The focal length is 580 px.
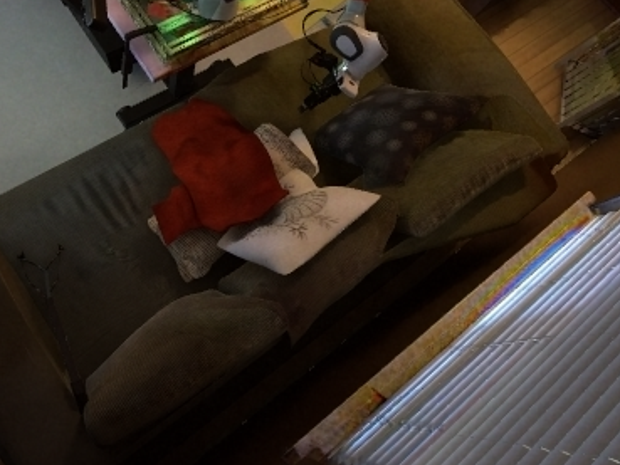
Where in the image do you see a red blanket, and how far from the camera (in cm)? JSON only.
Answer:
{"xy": [209, 150], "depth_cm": 198.9}

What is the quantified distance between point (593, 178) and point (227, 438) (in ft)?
5.68

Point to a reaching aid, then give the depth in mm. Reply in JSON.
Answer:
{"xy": [69, 365], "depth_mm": 1486}

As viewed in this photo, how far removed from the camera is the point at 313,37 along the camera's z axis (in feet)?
7.61

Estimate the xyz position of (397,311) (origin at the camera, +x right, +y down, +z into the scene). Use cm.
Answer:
(34.9, 31.6, 238.4)

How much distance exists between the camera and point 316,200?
175.4cm

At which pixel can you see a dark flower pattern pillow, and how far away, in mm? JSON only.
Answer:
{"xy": [394, 121], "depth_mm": 2041}

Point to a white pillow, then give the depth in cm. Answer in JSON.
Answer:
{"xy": [289, 244], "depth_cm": 164.1}

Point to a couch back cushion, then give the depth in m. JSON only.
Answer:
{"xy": [126, 398], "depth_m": 1.382}

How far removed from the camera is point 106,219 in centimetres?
191.0

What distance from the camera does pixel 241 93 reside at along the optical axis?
214.9 cm

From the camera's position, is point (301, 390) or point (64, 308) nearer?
point (64, 308)

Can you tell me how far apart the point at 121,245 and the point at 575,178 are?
1914 millimetres

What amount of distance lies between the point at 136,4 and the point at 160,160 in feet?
1.74

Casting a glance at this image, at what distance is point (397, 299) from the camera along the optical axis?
8.558ft

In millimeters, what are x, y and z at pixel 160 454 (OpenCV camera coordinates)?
(-492, 726, 1916)

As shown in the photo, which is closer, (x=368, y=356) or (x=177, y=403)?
(x=177, y=403)

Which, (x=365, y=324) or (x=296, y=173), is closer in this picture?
(x=296, y=173)

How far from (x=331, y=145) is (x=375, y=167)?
228mm

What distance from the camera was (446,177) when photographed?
188.1 centimetres

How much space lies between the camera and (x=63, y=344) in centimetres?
153.7

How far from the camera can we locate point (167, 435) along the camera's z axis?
193.4 centimetres
